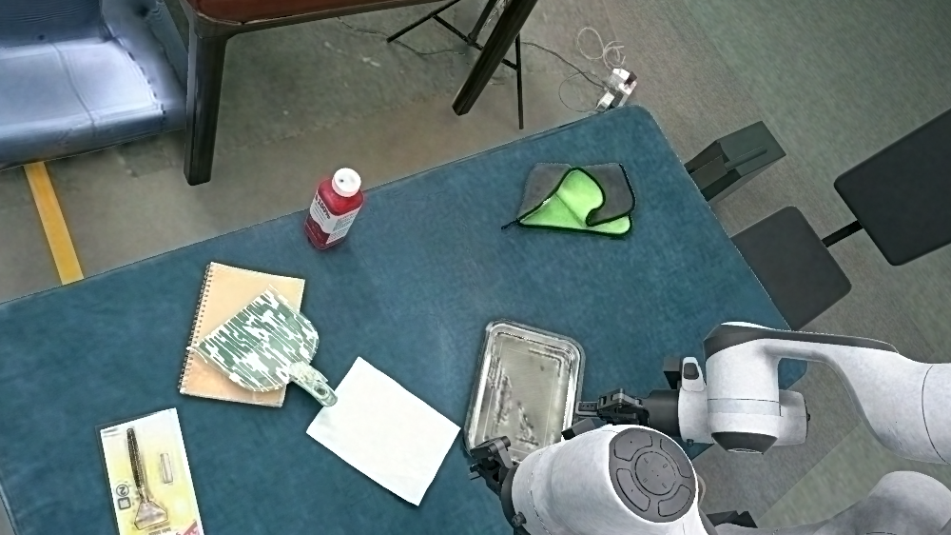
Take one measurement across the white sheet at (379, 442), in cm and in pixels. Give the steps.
Real size ≈ 14.8 cm
Opposite edges: (359, 471), (413, 395)
Apparent size = √((413 - 359)² + (471 - 395)²) = 93 px
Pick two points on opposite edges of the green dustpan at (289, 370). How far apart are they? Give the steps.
Real size ≈ 20.7 cm
Opposite edges: (230, 318), (330, 407)
Apparent size = √((330 - 230)² + (407 - 318)²) = 134 px
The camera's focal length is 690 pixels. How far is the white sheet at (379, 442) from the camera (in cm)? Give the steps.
Depth = focal length · real size / apparent size = 690 · 14.8 / 93 = 109.8 cm
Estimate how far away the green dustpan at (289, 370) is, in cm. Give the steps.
Depth = focal length · real size / apparent size = 690 · 20.7 / 134 = 106.6 cm
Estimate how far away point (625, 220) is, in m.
1.458
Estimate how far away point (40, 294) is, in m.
0.988
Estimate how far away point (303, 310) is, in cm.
112.4
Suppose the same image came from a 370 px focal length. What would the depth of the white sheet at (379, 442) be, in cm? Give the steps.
Depth = focal length · real size / apparent size = 370 · 14.8 / 93 = 58.9 cm
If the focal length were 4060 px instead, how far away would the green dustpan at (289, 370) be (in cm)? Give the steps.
Depth = focal length · real size / apparent size = 4060 · 20.7 / 134 = 627.2 cm
